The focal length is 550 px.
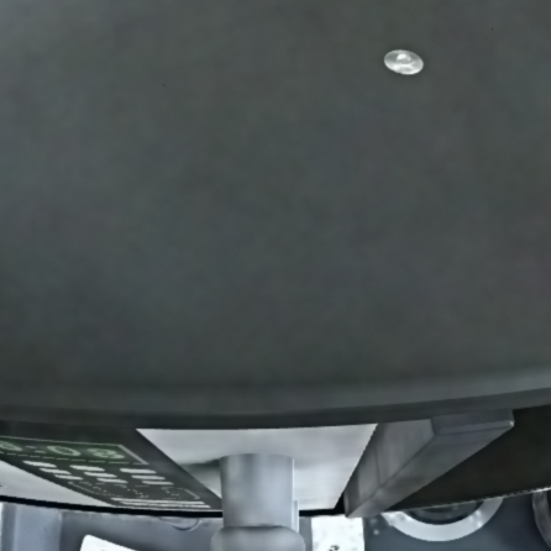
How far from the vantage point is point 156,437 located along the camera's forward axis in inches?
3.41

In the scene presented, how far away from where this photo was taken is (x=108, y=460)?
0.107 meters

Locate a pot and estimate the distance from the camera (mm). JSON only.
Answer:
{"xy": [545, 499], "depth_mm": 347}

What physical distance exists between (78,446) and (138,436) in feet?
0.061

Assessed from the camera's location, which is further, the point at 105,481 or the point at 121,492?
the point at 121,492

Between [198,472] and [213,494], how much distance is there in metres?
0.042

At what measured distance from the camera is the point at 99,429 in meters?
0.082

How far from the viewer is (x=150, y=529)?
45.1cm

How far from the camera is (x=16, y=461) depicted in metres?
0.118

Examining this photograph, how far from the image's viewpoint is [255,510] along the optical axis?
0.302 feet

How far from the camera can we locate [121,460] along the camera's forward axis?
0.106m

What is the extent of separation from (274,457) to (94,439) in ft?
0.107

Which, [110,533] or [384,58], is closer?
[384,58]

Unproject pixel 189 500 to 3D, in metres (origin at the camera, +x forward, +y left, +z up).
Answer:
(0.169, 0.029, -0.074)

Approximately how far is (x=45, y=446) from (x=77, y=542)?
0.430 m

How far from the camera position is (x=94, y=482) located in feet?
0.457

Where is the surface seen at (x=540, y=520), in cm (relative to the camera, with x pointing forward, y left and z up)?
(35.5, -19.6, -19.1)

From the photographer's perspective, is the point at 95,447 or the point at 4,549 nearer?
the point at 95,447
